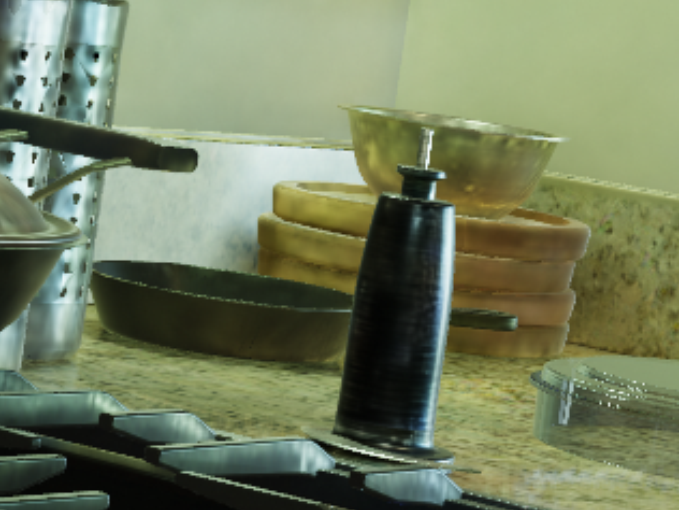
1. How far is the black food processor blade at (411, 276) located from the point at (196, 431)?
The black food processor blade at (411, 276) and the point at (196, 431) sit about 17 centimeters from each other.
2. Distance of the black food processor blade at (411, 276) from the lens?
In camera coordinates, the black food processor blade at (411, 276) has a depth of 156 centimeters.
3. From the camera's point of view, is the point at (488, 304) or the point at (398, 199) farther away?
Between the point at (398, 199) and the point at (488, 304), the object deeper in the scene is the point at (488, 304).
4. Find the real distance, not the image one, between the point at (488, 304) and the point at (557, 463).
The point at (488, 304) and the point at (557, 463) sit about 40 centimeters from each other.
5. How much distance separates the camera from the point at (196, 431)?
The camera is separated from the point at (196, 431) by 143 centimeters.
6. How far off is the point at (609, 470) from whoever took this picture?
The point at (609, 470) is at a depth of 167 centimeters.
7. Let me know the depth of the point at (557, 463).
The scene depth at the point at (557, 463) is 167 centimeters.
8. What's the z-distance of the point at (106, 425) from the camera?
The point at (106, 425) has a depth from the camera of 138 centimeters.
